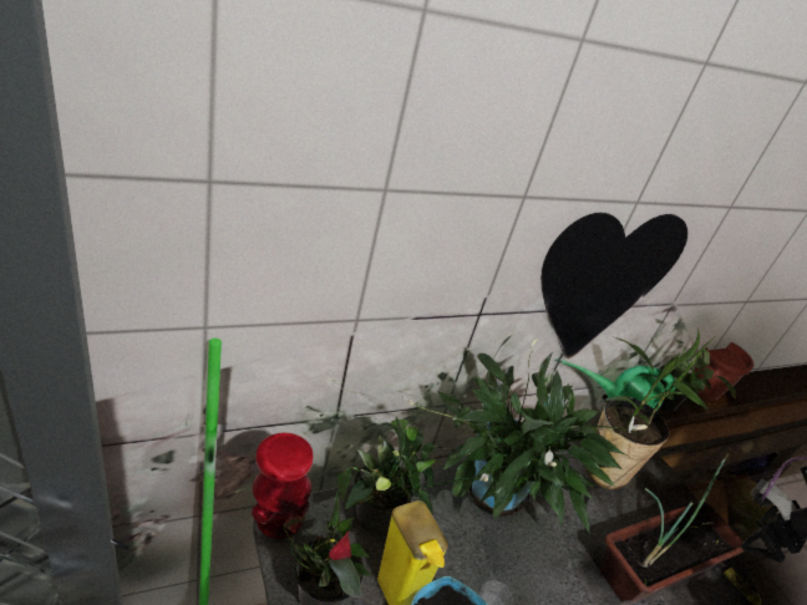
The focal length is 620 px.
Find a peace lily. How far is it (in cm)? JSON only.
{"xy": [533, 451], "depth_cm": 129.6}
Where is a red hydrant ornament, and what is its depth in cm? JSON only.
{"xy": [285, 479], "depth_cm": 123.2}
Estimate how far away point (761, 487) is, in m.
1.252
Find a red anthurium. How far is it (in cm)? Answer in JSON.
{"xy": [328, 570], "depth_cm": 116.9}
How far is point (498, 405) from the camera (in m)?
1.353
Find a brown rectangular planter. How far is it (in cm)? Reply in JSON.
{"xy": [614, 559], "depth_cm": 142.7}
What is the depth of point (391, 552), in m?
1.248
